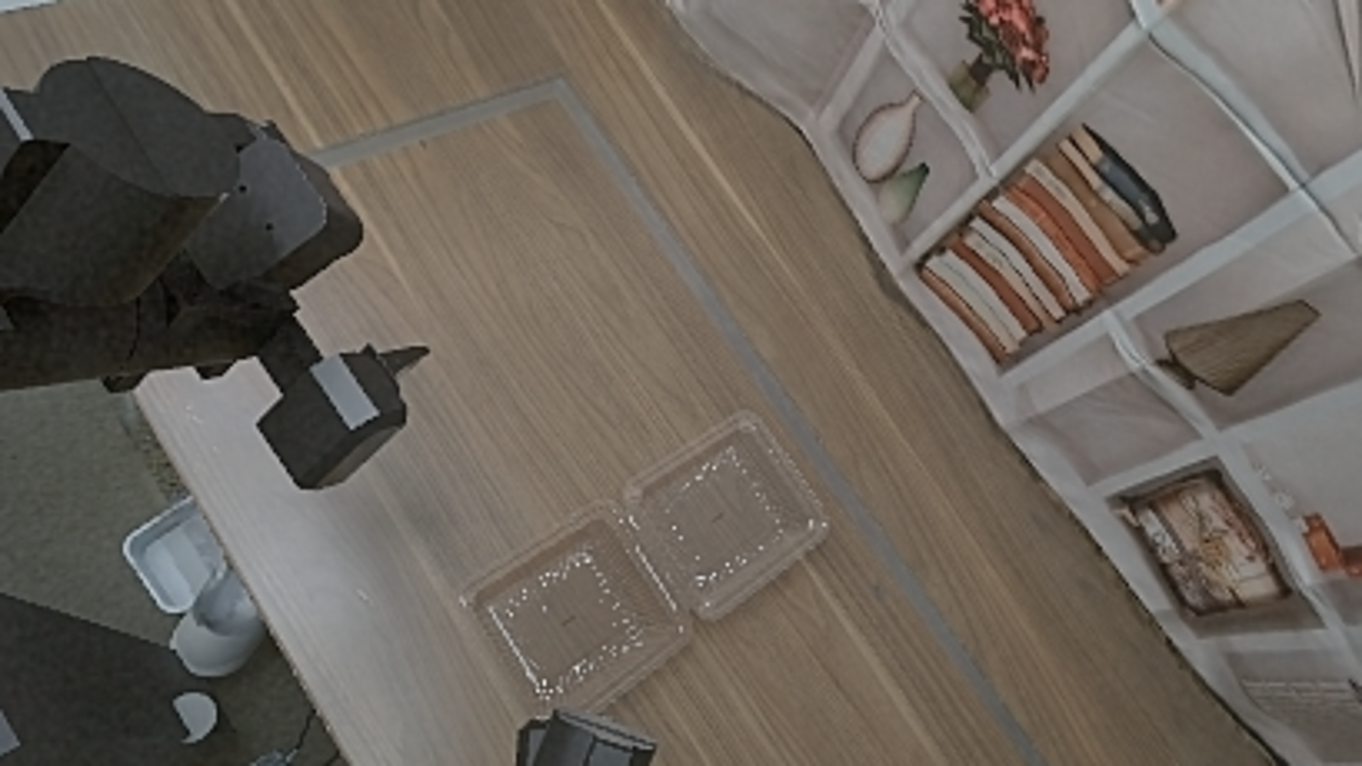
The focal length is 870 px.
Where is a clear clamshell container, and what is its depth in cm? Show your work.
Position in the image: (544, 657)
Opposite edges: (490, 671), (801, 479)
Apparent size = √((801 - 490)² + (671 - 479)²) = 365 px
True size ≈ 31.0 cm
Depth = focal length · true size / apparent size = 870 · 31.0 / 365 = 73.9 cm
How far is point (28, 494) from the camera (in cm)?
132.2
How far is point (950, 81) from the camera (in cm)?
80.1
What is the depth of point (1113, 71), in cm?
66.8
